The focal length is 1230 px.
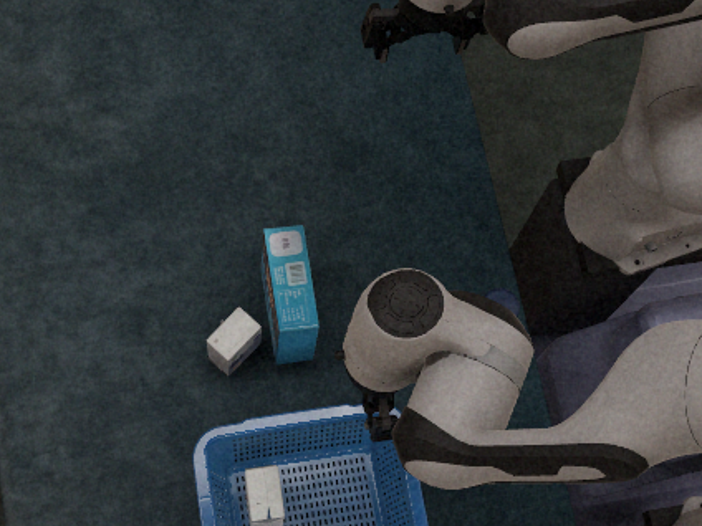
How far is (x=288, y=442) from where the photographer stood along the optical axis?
156.7 centimetres

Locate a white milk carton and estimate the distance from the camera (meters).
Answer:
[267, 493], 1.484 meters

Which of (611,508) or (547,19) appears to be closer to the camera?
(547,19)

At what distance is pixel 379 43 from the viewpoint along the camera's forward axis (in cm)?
141.0

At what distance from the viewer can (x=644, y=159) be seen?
4.965 ft

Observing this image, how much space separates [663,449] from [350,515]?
0.645 meters

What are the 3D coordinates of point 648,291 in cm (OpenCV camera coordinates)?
(50.9, 5.0, 211.2)

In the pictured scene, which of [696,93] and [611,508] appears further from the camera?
[611,508]

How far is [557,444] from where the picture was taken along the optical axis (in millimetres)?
1057

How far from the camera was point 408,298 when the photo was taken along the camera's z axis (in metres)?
1.141

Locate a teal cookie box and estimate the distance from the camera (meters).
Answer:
[287,247], 1.535 meters

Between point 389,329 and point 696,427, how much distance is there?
0.950 ft

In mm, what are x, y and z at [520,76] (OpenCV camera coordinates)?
(364, -400, 2644)

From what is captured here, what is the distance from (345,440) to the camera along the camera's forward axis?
5.231 feet

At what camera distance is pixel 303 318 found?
150.6 cm

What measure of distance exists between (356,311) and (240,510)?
0.505 metres

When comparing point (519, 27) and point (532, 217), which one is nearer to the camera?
point (519, 27)

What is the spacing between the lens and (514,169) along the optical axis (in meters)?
2.571

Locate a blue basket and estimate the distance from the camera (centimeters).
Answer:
(222,454), 155.1 centimeters

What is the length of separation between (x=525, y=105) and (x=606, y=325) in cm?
87.8
